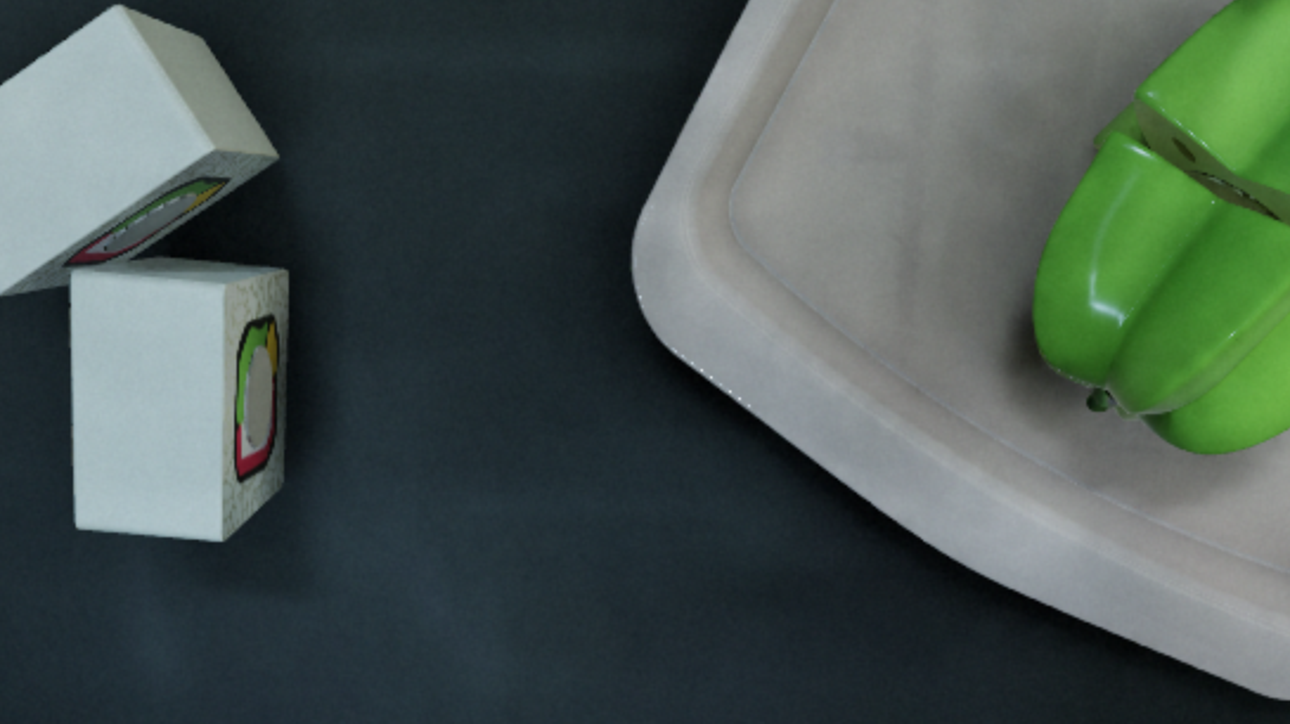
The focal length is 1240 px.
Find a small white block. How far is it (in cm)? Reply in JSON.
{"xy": [164, 412], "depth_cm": 17.4}
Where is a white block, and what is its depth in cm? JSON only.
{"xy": [121, 169], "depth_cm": 16.5}
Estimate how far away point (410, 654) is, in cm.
22.5
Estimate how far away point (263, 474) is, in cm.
20.1
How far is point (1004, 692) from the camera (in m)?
0.227
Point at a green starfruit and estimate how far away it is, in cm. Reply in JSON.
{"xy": [1255, 334], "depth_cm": 16.4}
